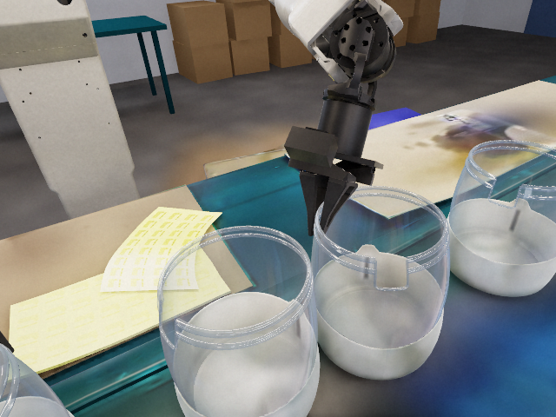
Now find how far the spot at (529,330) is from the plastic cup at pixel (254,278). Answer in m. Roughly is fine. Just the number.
0.38
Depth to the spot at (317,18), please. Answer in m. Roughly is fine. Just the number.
0.44
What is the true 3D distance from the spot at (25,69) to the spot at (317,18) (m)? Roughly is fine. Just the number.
0.61
